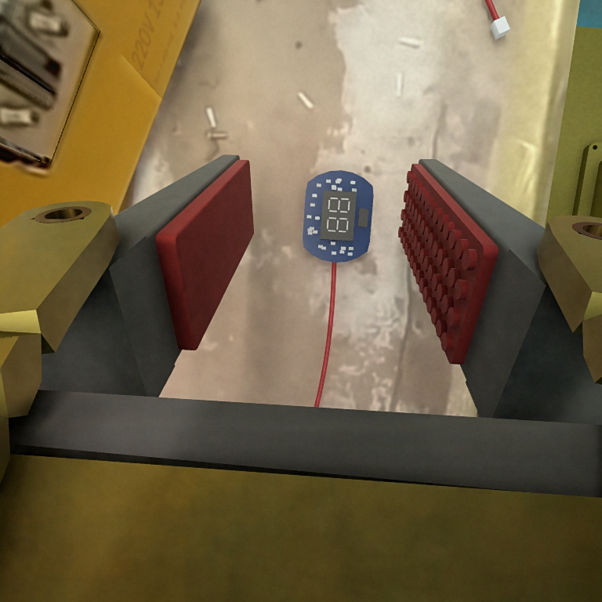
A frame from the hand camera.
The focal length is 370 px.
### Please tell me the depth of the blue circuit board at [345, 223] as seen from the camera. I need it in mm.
124mm

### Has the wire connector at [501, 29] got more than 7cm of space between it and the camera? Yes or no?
yes

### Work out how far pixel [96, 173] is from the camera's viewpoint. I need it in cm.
10.9cm

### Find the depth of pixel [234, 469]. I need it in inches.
0.9in

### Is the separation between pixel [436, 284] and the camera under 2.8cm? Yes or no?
no

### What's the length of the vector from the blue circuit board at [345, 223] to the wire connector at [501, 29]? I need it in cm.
7.9cm

